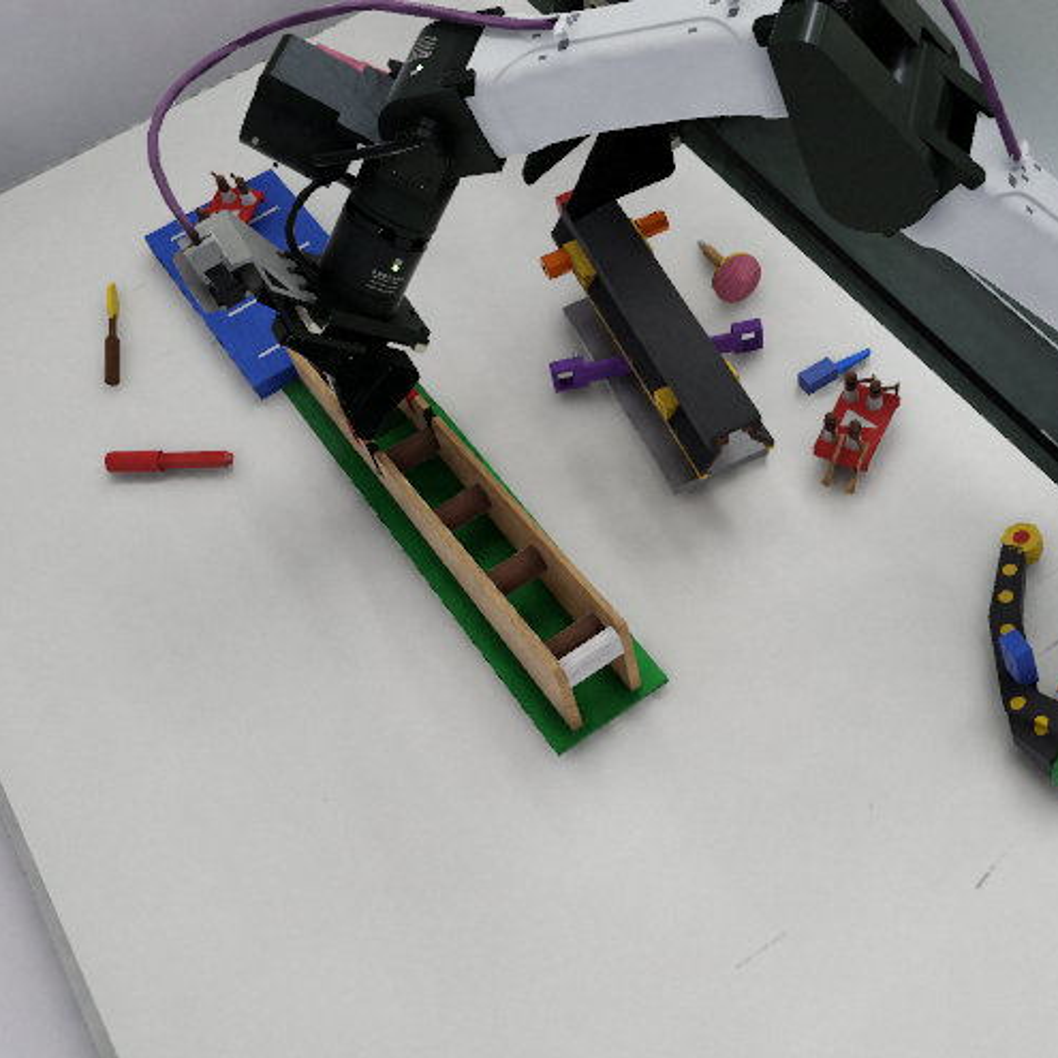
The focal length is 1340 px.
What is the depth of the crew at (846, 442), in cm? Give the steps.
True span: about 8.1 cm
Edge pixels: (825, 485), (878, 378)
Span in pixels = sqrt((878 - 825)^2 + (485 - 378)^2) = 119 px
Depth = focal length * true span / span in pixels = 1340 * 8.1 / 119 = 91.2 cm
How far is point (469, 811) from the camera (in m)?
0.850
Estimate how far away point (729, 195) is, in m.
1.100
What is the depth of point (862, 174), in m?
0.677
